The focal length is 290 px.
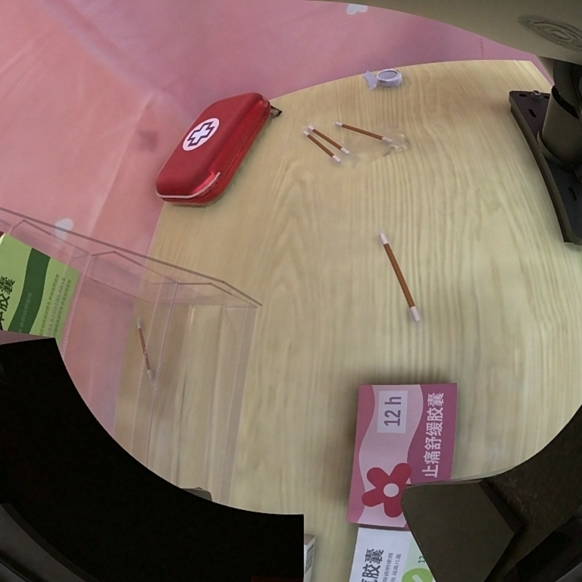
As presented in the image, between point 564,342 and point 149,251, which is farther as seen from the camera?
point 149,251

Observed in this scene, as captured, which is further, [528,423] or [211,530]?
[528,423]

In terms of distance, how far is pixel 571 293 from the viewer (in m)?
0.153

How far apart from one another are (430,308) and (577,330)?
5.18 inches

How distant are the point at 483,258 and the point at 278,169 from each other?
0.246m

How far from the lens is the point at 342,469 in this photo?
0.620 feet

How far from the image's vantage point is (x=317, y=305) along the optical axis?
0.808 ft

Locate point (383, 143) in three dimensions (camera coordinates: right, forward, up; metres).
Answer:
(0.102, 0.277, 0.161)

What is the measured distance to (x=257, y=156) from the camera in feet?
1.161

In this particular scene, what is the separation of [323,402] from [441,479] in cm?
10.9

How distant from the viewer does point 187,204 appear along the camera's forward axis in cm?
38.1

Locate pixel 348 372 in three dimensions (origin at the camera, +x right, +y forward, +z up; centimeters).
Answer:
(4.5, 21.5, -6.3)

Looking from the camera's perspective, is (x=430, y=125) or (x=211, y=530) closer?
(x=211, y=530)

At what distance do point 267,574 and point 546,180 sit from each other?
32.1 cm

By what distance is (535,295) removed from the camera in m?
0.169

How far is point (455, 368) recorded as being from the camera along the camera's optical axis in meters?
0.182

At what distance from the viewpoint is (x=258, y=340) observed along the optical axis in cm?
25.8
